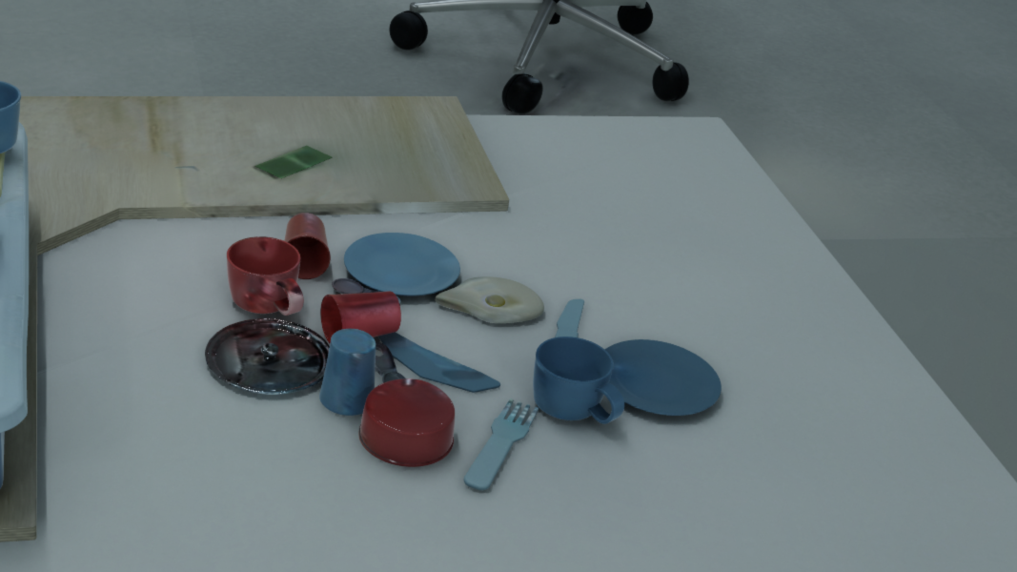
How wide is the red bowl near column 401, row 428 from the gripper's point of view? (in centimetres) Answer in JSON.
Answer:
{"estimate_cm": 6.6}
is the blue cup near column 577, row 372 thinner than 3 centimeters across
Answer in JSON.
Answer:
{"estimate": false}
